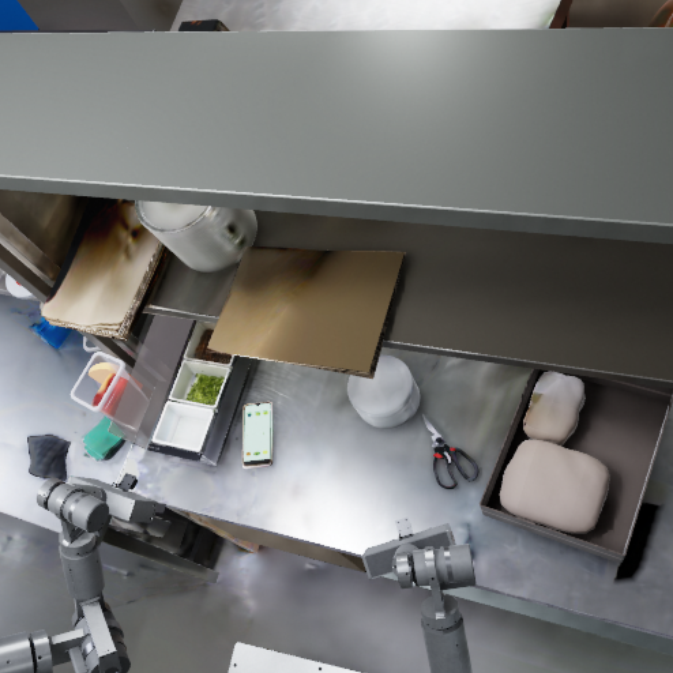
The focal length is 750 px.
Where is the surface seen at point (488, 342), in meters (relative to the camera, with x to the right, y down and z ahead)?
(0.252, 0.012, 1.248)

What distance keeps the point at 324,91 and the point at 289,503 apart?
0.974 m

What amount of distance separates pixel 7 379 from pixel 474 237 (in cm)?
145.3

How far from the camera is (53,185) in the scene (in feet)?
3.650

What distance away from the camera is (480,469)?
5.302 feet

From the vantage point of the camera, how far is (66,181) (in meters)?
1.091

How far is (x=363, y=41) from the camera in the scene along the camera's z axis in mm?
1055

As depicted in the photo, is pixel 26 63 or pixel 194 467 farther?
pixel 194 467

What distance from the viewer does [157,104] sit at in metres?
1.108

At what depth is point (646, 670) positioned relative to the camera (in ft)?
6.845

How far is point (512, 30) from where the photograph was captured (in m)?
0.993

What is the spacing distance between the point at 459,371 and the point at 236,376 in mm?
539

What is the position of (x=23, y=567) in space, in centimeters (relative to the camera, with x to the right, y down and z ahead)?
(-118.9, 87.8, 274.5)

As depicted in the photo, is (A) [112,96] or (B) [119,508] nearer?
(A) [112,96]

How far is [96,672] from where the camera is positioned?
4.365ft

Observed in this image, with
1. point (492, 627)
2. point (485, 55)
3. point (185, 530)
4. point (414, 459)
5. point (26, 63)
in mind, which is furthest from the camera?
point (185, 530)

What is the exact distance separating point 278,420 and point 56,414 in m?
0.670
